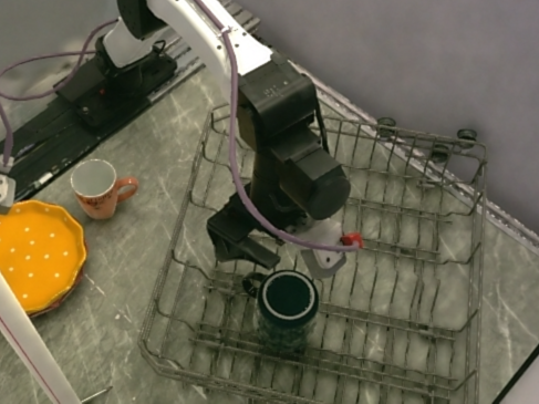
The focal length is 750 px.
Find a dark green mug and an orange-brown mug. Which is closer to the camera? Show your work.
Dark green mug: pixel (283, 328), depth ≈ 98.2 cm
Orange-brown mug: pixel (85, 186), depth ≈ 118.4 cm
Depths: 98.2 < 118.4
Answer: dark green mug
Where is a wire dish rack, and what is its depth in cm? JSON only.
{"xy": [435, 154], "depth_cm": 119.5}
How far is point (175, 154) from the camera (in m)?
1.26
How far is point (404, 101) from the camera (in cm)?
125.5
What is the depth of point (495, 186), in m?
1.21
